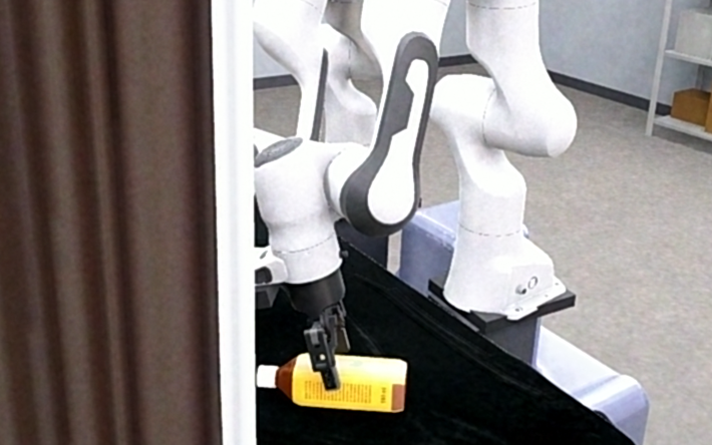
From the viewpoint of this photo, the spot at (367,261) is 1592 millimetres away.
From the spot at (367,261) to the spot at (133,198) it is 1090 millimetres.
Measured from the camera, the spot at (123,132) is 499 millimetres away.
The scene depth at the spot at (133,198) is 518 millimetres.
